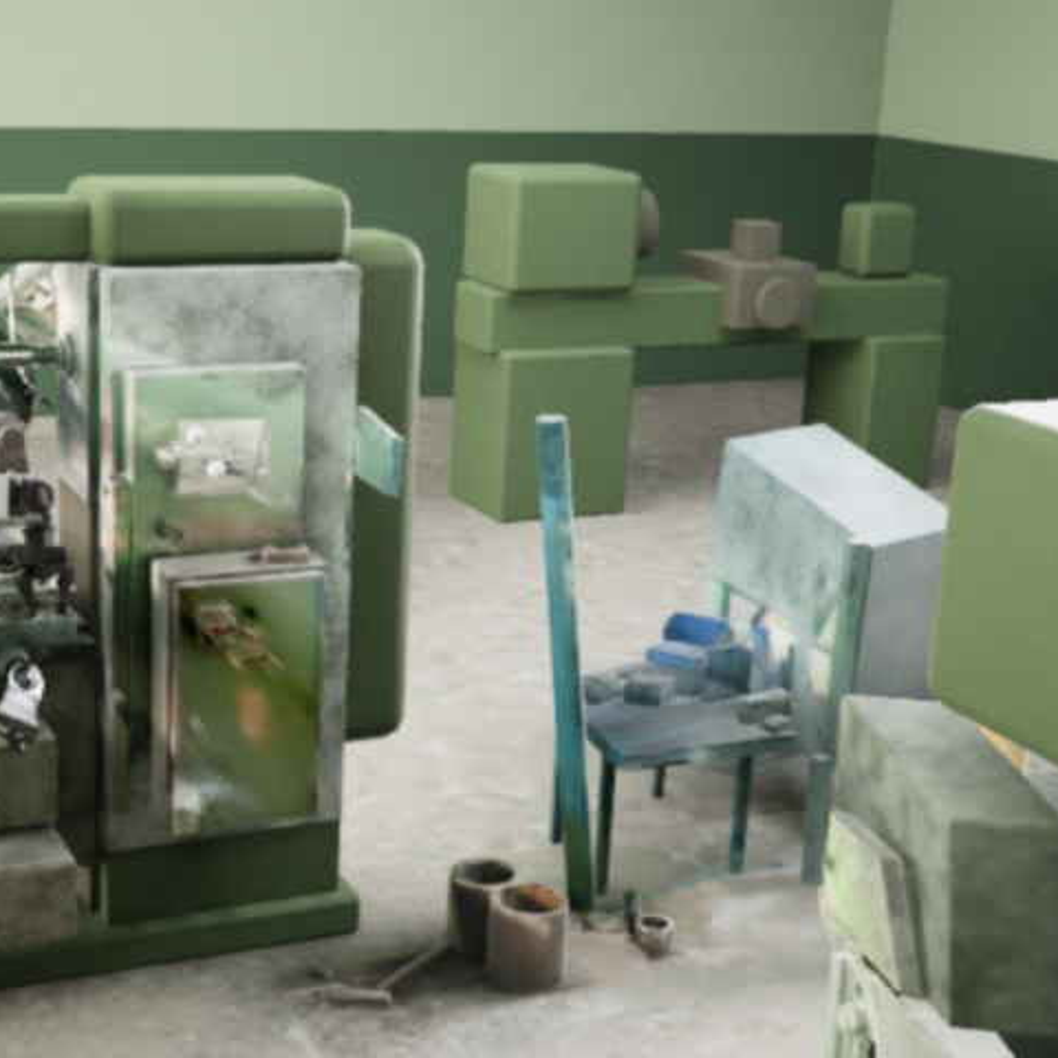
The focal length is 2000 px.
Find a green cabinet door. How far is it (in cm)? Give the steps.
Location: (272, 691)
Edges: (246, 826), (249, 577)
Size in pixels = √((249 − 246)² + (826 − 577)²) = 249 px
True size ≈ 55.2 cm
Distance = focal length × true size / size in pixels = 2000 × 55.2 / 249 = 443.4 cm
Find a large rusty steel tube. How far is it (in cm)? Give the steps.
Location: (516, 933)
Edges: (523, 989), (530, 881)
Size in pixels = √((530 − 523)² + (989 − 881)²) = 108 px
True size ≈ 24.6 cm
Distance = focal length × true size / size in pixels = 2000 × 24.6 / 108 = 455.6 cm
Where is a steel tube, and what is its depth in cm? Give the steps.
Location: (472, 918)
Edges: (454, 939), (494, 860)
Size in pixels = √((494 − 454)² + (939 − 860)²) = 89 px
True size ≈ 21.2 cm
Distance = focal length × true size / size in pixels = 2000 × 21.2 / 89 = 476.4 cm
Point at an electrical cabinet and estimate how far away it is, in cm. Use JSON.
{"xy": [188, 574], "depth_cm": 410.9}
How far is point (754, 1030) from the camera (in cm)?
435.4
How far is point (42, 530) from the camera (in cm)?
373.9
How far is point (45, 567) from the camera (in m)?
3.72
